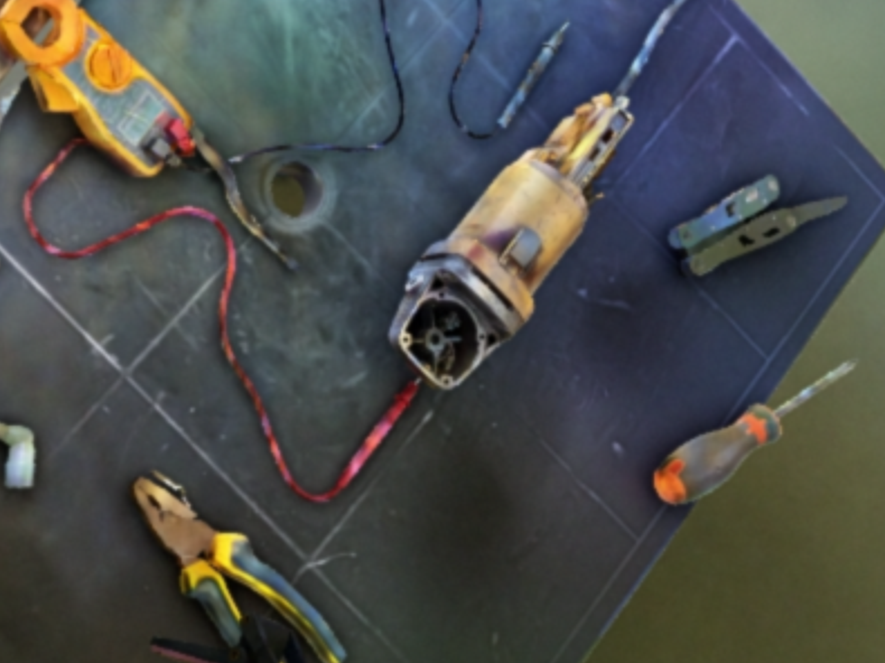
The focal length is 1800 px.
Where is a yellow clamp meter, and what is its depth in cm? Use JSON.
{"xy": [68, 63], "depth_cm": 118.5}
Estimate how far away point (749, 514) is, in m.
2.184
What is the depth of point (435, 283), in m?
1.240
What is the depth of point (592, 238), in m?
1.349
